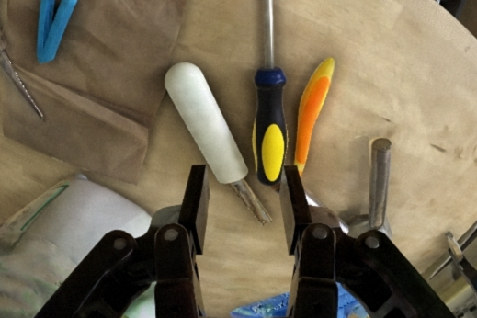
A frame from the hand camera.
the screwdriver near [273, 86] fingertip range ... 0.073 m.
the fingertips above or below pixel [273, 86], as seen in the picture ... Below.
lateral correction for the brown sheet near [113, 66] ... 0.100 m left.
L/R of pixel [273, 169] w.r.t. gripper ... Right.
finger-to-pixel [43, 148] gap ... 0.224 m.
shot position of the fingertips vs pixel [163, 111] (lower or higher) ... Lower.
